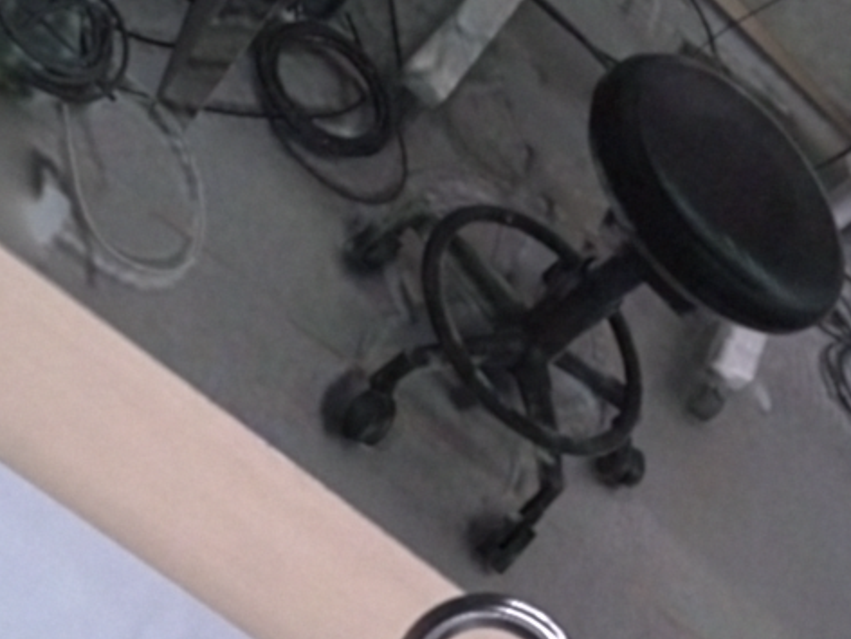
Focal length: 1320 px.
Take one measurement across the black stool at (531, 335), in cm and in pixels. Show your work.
Real span ≈ 54.4 cm
Endpoints: (363, 444), (805, 160)
Apparent span = sqrt((805 - 363)^2 + (444 - 160)^2) = 525 px
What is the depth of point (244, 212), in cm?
148.6
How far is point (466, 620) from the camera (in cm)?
10.0
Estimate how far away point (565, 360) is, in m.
1.58
